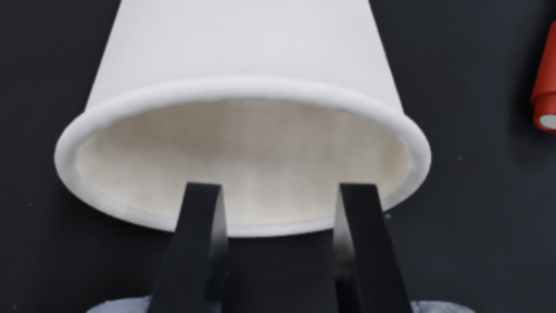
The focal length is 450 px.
Operator: Distance of pixel [106, 221] from the lens? Report lengths in metres. Leave out the unit.
Robot: 0.153
Operator: How distant is pixel [110, 84] from pixel [329, 192]? Report lengths in metres. Leave out the unit.
Robot: 0.081
Operator: Please tell me the depth of pixel [110, 84] as seen from the camera. Report lengths in metres. Leave out the unit.
Robot: 0.089
Operator: camera to pixel [481, 293] longer than camera to pixel [399, 309]?
Robot: Yes
Operator: Compute the depth of pixel [329, 192] in camera coordinates. Report lengths in metres. Leave out the unit.
Robot: 0.146
Operator: Quick one: depth of pixel [258, 253]? Report lengths in metres. Leave out the unit.
Robot: 0.151
Operator: Find the depth of pixel [302, 276]. Report lengths in metres. Leave out the unit.
Robot: 0.149
